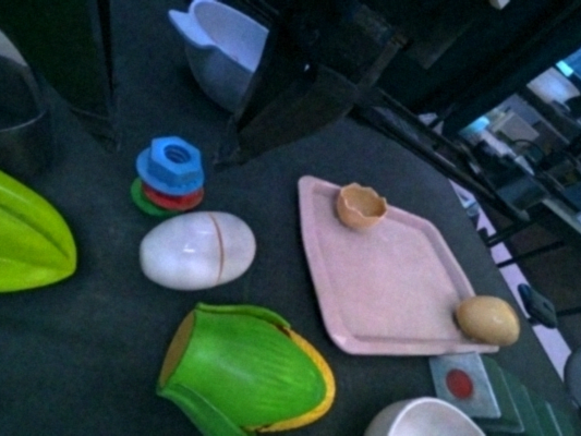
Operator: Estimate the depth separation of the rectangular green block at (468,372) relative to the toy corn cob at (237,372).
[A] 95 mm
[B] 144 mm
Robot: [A] 95 mm
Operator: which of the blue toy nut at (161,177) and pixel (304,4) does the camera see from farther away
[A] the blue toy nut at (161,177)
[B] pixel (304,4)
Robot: [A] the blue toy nut at (161,177)
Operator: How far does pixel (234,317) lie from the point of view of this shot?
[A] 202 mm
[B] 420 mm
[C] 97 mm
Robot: [C] 97 mm
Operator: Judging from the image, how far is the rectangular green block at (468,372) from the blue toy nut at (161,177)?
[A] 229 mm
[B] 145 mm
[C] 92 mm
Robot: [A] 229 mm
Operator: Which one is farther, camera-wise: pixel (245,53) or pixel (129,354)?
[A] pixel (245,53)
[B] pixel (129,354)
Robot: [A] pixel (245,53)
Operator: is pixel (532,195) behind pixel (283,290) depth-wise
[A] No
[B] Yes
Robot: [B] Yes
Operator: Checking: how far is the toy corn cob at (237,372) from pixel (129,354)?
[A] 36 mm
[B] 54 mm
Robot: [B] 54 mm
